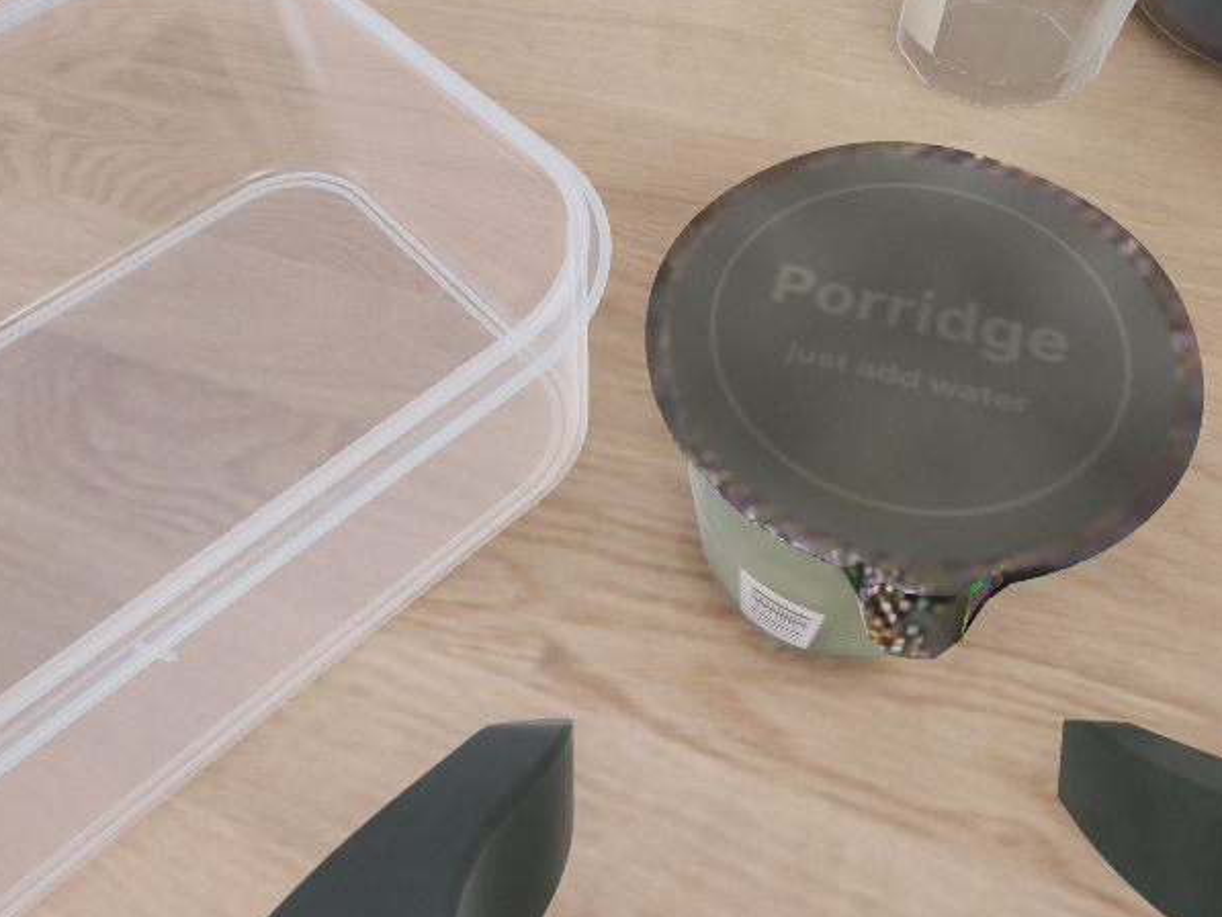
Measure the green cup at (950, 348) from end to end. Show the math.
True size ≈ 9.3 cm
Endpoints: (696, 509), (1131, 235)
Size in pixels = √((1131 - 696)² + (509 - 235)²) = 514 px
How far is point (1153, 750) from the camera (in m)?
0.119
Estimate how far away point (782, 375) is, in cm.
13.7
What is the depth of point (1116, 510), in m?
0.123
